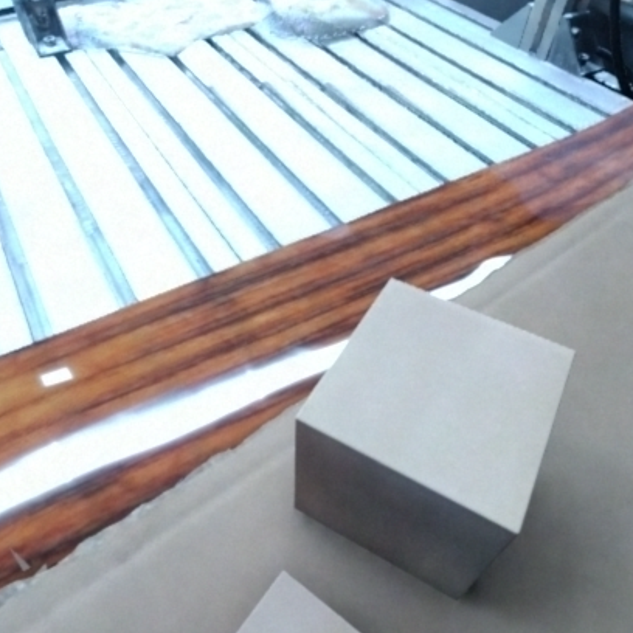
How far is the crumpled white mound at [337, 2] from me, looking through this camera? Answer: About 481 millimetres
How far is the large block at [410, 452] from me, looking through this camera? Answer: About 129 millimetres
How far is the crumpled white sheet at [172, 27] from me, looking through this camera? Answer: About 463 millimetres
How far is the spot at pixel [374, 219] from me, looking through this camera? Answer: About 298 millimetres
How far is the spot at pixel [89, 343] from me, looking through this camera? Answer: About 232 millimetres
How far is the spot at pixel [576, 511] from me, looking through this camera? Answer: About 178 millimetres
